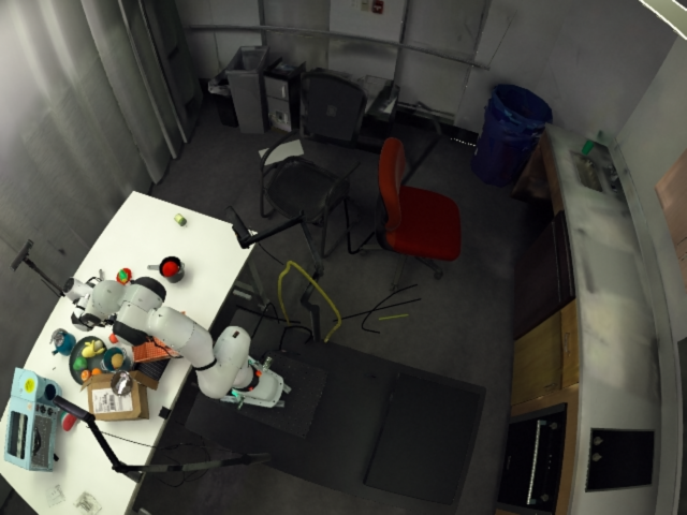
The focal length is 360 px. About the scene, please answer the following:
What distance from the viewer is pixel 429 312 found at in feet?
7.887

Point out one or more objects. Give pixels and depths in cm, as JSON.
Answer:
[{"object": "brown cardboard box", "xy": [127, 409], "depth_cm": 116.4}, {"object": "black pot", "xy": [155, 267], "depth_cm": 154.3}, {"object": "black office chair", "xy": [319, 194], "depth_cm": 231.8}, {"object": "glass lid", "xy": [121, 381], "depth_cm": 119.3}, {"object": "blue kettle", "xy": [70, 340], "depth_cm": 134.7}, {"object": "light blue toaster oven", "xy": [39, 453], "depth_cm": 97.4}]

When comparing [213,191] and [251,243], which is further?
[213,191]

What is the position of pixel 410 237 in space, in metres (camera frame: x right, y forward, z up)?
(0.407, 2.130, 0.120)

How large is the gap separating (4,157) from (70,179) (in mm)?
592

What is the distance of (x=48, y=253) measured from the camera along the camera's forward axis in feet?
5.839

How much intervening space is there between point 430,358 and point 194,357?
5.486 feet

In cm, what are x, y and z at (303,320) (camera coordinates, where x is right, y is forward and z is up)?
(-26.8, 233.7, -41.9)

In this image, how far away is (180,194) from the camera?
9.332ft

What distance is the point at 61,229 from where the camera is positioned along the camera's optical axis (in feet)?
6.104

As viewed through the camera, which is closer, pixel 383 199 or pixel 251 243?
pixel 251 243

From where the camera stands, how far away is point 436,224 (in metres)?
2.212

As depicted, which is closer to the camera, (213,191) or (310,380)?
(310,380)

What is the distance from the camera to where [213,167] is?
3014mm

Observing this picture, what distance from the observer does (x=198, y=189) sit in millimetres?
2880

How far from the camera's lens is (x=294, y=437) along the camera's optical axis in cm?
131.2

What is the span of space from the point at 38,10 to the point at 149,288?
1868 mm

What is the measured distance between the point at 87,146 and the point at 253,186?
1.417 metres
